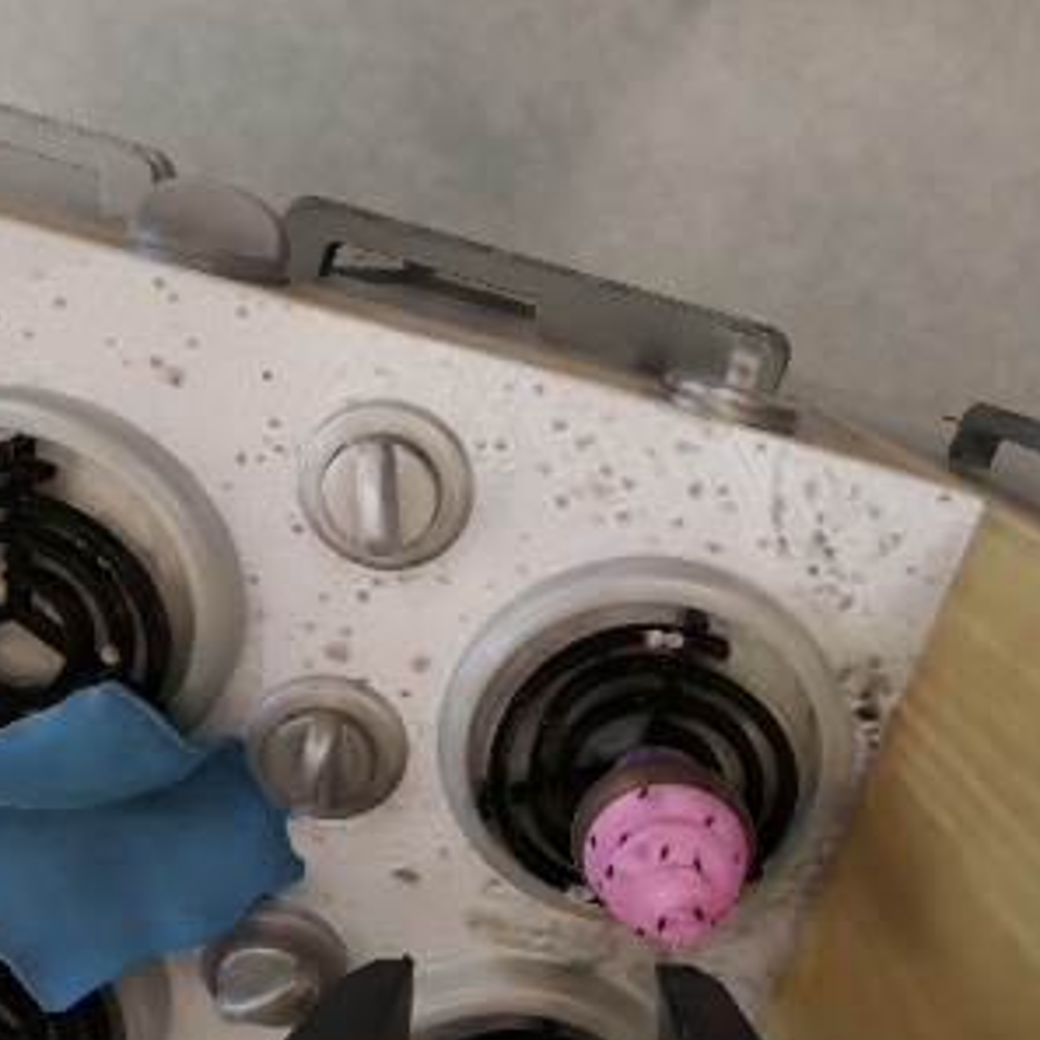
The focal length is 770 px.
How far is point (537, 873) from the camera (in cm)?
25.2
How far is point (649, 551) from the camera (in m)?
0.24
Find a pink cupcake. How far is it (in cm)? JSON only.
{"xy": [677, 838], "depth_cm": 19.7}
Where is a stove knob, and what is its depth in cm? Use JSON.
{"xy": [313, 761], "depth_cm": 24.1}
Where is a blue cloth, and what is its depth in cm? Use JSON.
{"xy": [50, 803], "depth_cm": 23.4}
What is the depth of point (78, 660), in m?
0.23
